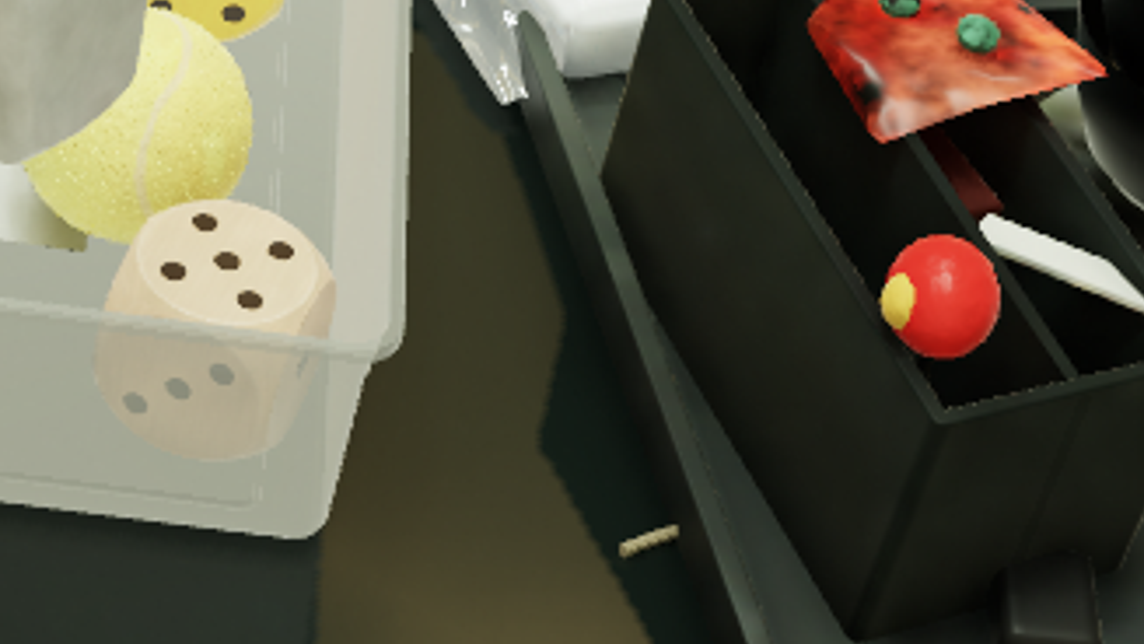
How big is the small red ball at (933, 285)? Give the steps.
Physical size ≈ 2.8 cm
Edge pixels: (909, 248), (974, 346)
Size in the image = √((974 - 909)² + (346 - 248)²) = 118 px
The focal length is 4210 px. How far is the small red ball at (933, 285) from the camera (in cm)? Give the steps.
Distance = focal length × physical size / size in the image = 4210 × 2.8 / 118 = 99.9 cm
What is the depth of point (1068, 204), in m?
1.091
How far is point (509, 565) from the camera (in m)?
1.083
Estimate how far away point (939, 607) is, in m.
1.070
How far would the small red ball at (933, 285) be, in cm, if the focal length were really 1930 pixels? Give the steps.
Distance = focal length × physical size / size in the image = 1930 × 2.8 / 118 = 45.8 cm
